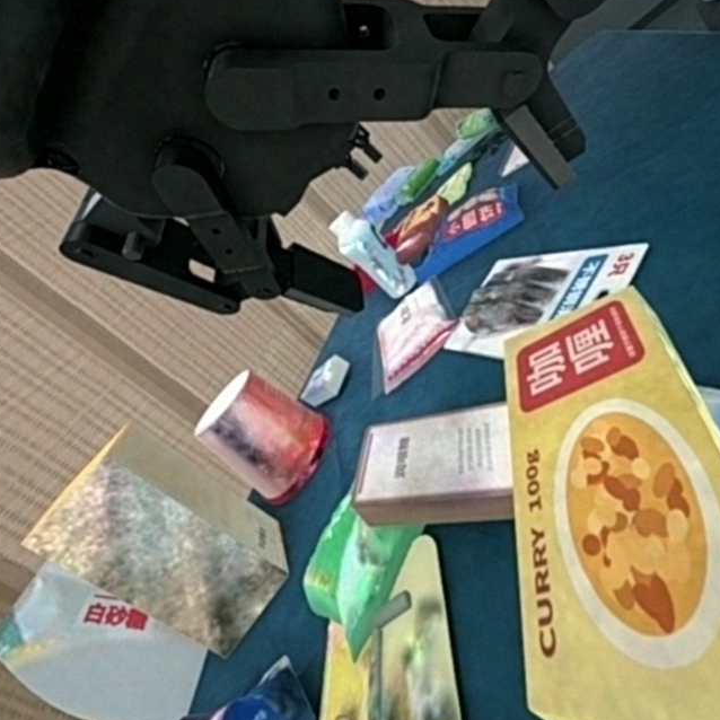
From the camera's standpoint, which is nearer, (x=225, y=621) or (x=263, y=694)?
(x=263, y=694)

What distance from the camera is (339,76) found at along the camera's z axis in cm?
5.7

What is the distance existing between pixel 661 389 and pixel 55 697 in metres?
0.469

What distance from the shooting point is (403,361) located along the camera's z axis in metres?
0.421

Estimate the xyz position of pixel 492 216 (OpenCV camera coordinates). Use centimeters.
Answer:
(18.1, -20.8, 45.8)

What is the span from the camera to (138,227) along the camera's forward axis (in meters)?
0.105

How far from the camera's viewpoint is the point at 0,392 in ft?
3.321

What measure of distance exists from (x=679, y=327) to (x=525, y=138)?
211 millimetres

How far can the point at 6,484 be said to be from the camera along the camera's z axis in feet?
3.332

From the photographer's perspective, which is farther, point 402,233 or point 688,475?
point 402,233

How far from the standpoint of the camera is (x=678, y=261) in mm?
244

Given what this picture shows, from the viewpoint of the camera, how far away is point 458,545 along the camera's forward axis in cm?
26.2

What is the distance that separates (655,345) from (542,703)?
127 millimetres

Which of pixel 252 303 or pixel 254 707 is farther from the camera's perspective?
pixel 252 303

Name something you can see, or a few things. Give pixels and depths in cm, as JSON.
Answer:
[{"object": "green package", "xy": [332, 576], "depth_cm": 28.6}, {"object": "cup", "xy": [266, 439], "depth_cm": 43.5}]

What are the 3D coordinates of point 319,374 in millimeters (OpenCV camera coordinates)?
(-57, -1, 540)

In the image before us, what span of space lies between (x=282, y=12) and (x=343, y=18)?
0.49 inches

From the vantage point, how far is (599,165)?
0.381m
